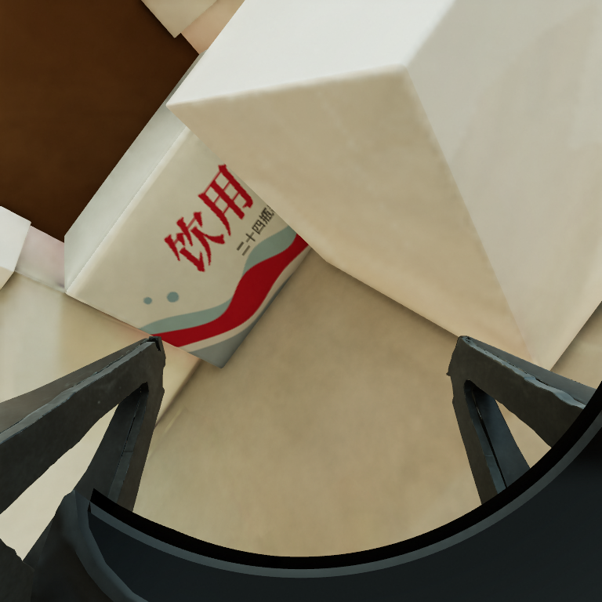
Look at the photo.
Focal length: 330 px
Give me the range from the camera to pixel x=146, y=372. approximately 93 millimetres
Depth of pixel x=30, y=194 from the viewer? approximately 481 millimetres
How far apart are pixel x=210, y=328 and pixel x=441, y=217 in real space, point to point? approximately 323 millimetres
Range to pixel x=238, y=101? approximately 139 millimetres
